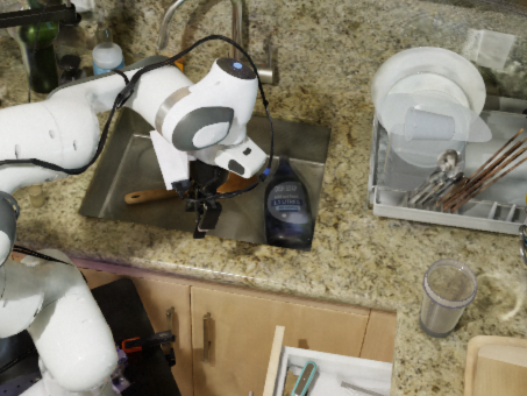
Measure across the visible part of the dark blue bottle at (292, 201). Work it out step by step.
Physical size ≈ 11.2 cm
Edge pixels: (264, 203), (310, 200)
Size in the image = sqrt((310 - 264)^2 + (203 - 200)^2) = 46 px
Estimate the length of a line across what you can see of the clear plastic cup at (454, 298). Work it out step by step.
Physical size ≈ 9.4 cm
Edge pixels: (423, 296), (472, 300)
Size in the image = sqrt((472 - 423)^2 + (300 - 296)^2) = 49 px
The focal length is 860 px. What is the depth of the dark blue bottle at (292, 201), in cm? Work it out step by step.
Distance from the camera = focal length * physical size / size in the image = 860 * 11.2 / 46 = 209.4 cm
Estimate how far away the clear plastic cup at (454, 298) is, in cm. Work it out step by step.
Distance from the camera = focal length * physical size / size in the image = 860 * 9.4 / 49 = 165.0 cm
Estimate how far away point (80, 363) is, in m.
1.270
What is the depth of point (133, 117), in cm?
219.5
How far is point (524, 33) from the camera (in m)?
2.001
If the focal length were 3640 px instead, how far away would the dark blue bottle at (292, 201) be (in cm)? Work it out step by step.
Distance from the camera = focal length * physical size / size in the image = 3640 * 11.2 / 46 = 886.3 cm
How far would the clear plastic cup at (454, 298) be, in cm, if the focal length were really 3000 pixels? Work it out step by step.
Distance from the camera = focal length * physical size / size in the image = 3000 * 9.4 / 49 = 575.5 cm
